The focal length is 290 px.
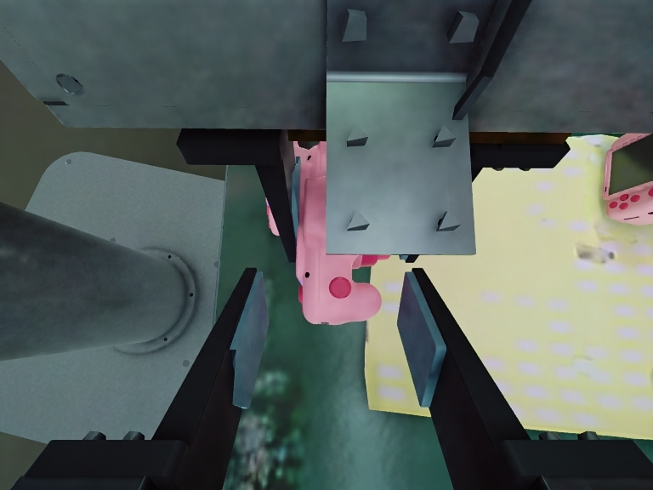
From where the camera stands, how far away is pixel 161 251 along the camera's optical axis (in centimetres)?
57.4

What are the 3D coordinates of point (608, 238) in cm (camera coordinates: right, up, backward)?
(23.8, 0.5, -24.9)

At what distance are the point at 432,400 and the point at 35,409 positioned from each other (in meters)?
0.73

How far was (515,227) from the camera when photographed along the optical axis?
0.25 m

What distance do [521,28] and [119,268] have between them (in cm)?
45.2

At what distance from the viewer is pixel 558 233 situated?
249 millimetres

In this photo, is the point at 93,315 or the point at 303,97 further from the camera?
the point at 93,315

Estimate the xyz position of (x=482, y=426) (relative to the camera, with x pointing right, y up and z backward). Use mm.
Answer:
(34, -39, -64)

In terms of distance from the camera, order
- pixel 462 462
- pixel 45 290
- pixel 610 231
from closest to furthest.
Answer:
1. pixel 462 462
2. pixel 610 231
3. pixel 45 290

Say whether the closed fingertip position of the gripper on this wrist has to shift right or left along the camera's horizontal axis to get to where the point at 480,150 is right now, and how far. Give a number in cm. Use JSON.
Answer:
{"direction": "right", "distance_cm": 3.8}

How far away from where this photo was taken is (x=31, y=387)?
1.723 ft

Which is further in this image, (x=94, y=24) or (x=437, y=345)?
(x=437, y=345)

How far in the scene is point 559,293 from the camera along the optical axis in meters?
0.23

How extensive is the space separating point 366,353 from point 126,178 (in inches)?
25.49

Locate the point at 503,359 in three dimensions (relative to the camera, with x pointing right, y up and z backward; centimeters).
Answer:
(13.2, -8.5, -21.9)

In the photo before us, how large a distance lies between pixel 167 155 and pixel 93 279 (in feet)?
3.05

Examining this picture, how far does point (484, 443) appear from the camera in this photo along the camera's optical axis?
63 millimetres

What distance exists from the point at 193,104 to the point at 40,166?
148.7 centimetres

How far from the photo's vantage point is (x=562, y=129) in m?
0.07

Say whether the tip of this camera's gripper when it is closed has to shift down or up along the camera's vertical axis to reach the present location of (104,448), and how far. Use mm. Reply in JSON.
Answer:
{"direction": "down", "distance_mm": 16}

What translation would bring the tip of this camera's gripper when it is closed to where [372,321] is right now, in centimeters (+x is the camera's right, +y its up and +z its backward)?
(3.3, -3.8, -10.6)

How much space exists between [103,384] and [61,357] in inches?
3.77

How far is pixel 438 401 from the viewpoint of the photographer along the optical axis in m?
0.09

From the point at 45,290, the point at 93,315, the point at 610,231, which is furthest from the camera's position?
the point at 93,315

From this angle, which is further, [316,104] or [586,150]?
[586,150]

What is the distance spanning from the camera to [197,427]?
6.3 centimetres

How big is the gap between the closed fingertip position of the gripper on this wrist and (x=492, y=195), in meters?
0.21
